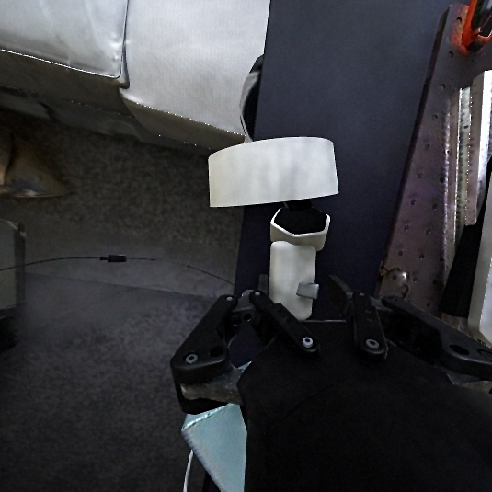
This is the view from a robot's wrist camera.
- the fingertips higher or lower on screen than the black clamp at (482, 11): Lower
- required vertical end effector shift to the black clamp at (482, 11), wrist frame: Up: 21 centimetres
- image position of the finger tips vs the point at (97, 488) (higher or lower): Higher
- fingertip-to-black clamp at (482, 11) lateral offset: Right: 14 centimetres
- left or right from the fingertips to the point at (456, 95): Right
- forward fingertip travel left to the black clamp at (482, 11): 5 centimetres
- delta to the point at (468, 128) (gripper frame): Right: 15 centimetres; up: 13 centimetres; forward: 4 centimetres
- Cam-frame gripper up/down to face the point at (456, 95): Up
